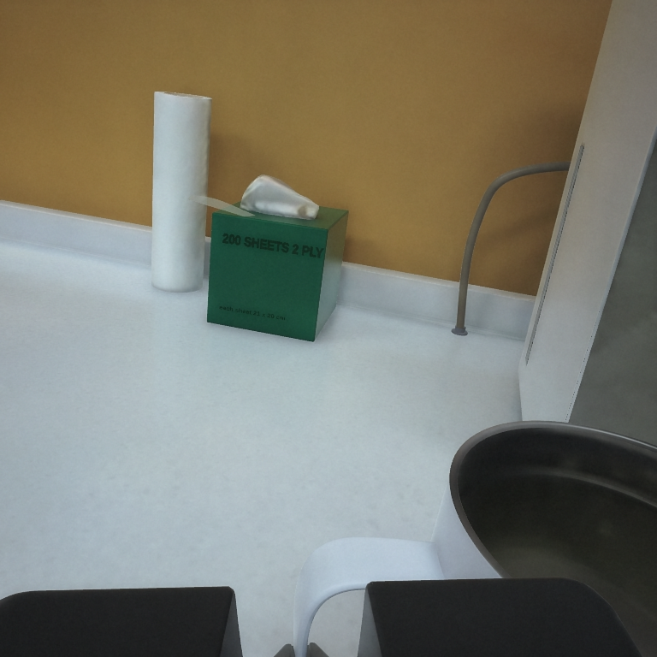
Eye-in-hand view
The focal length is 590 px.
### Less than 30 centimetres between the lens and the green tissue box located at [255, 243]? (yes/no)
No.

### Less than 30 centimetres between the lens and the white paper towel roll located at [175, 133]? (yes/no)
No.

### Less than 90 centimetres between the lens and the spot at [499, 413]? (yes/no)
Yes.

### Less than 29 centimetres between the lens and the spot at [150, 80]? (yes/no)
No.

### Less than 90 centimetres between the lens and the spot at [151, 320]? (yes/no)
Yes.

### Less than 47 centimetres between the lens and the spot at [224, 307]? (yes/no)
No.

